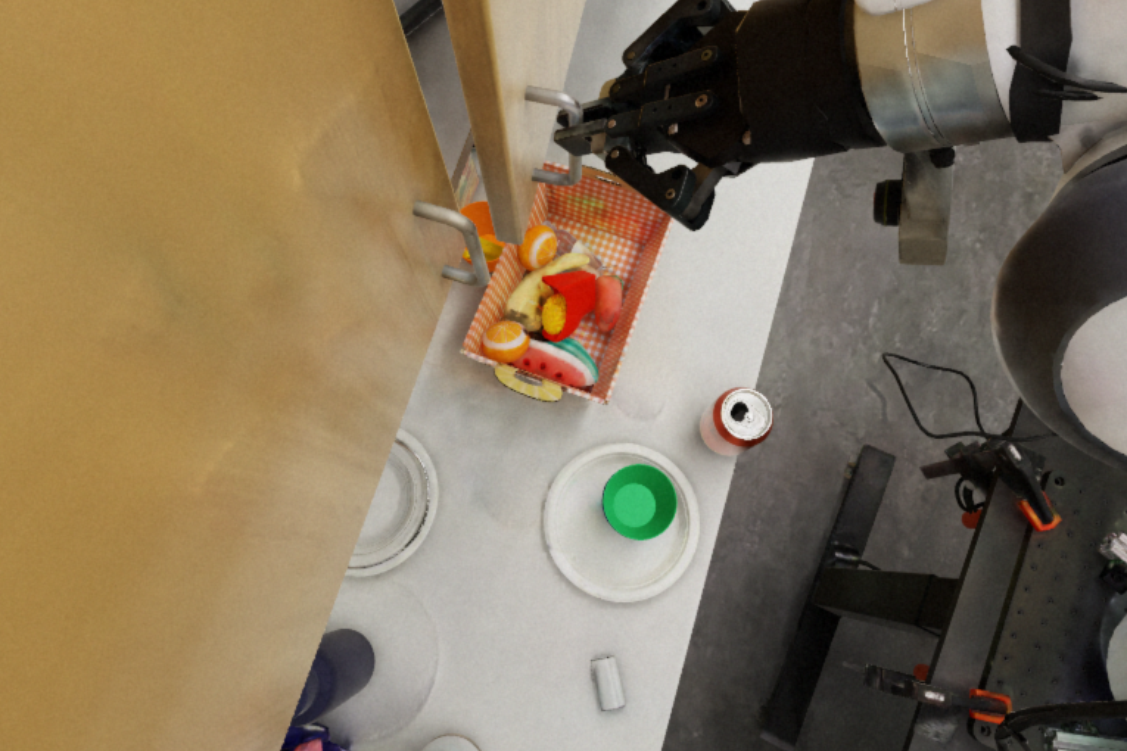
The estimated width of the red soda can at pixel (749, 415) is 0.064 meters.
